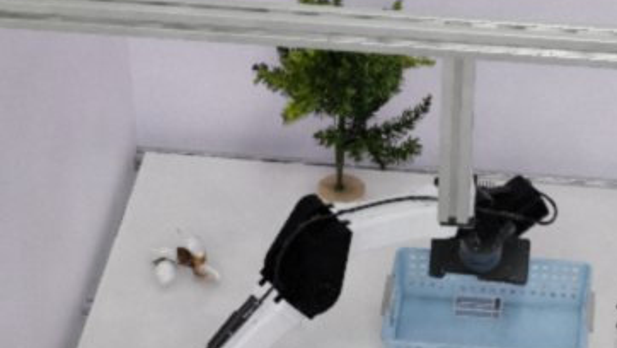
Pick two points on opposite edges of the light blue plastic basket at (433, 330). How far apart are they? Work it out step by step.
Actual span ≈ 29.9 cm
Edges: (380, 312), (593, 330)
Apparent span = √((593 - 380)² + (330 - 312)²) = 214 px
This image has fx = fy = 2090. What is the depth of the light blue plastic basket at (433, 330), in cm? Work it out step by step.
Distance from the camera = focal length · actual span / apparent span = 2090 · 29.9 / 214 = 292.0 cm
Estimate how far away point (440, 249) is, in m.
2.92
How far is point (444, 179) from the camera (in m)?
2.01
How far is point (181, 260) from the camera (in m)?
3.11
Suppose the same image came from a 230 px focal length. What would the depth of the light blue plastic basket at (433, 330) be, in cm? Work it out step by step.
Distance from the camera = focal length · actual span / apparent span = 230 · 29.9 / 214 = 32.1 cm
